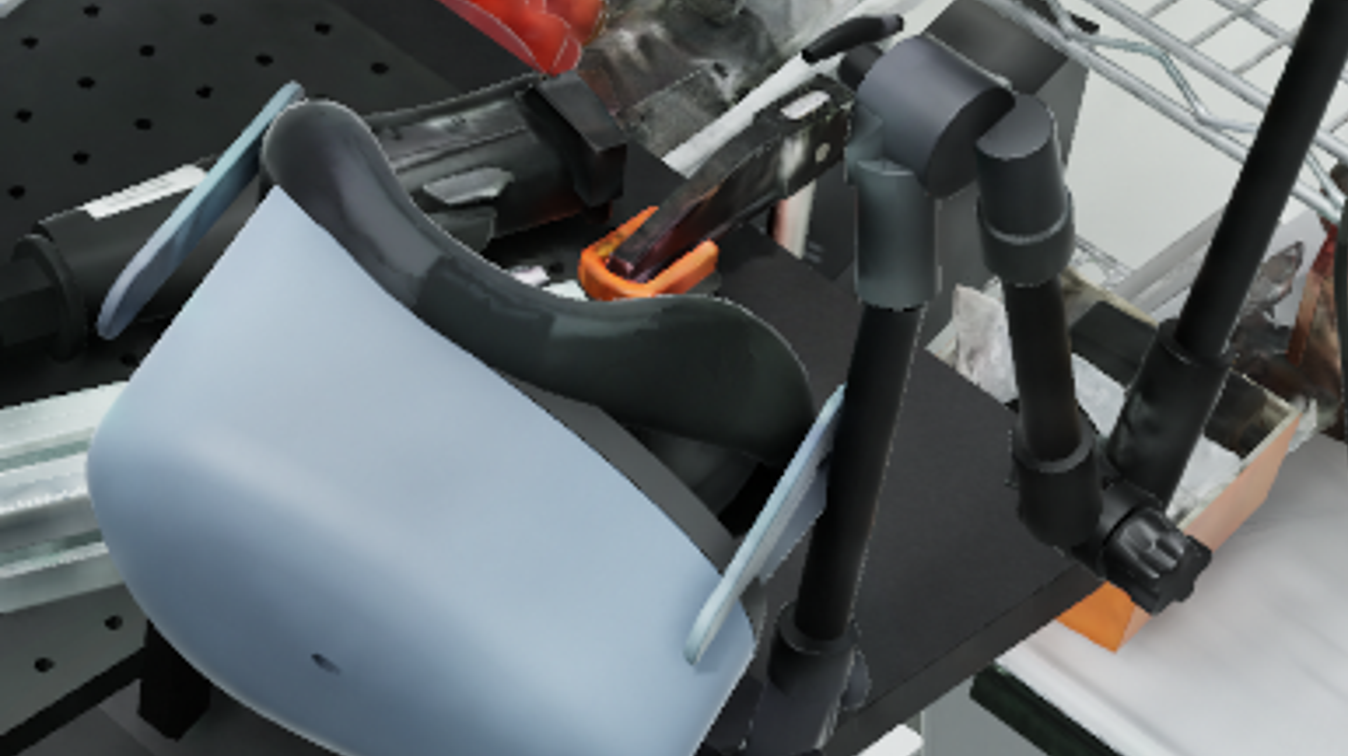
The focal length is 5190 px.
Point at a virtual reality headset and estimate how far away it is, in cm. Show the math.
Pixel: (586, 495)
Opposite edges: (101, 310), (759, 642)
Span in the image = sqrt((759 - 101)**2 + (642 - 310)**2) = 737 px
Real span ~ 19.3 cm
Distance from the camera = focal length * real span / span in the image = 5190 * 19.3 / 737 = 135.9 cm
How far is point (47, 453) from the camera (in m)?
1.433
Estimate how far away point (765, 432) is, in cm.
136.0
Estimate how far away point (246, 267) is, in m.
1.336
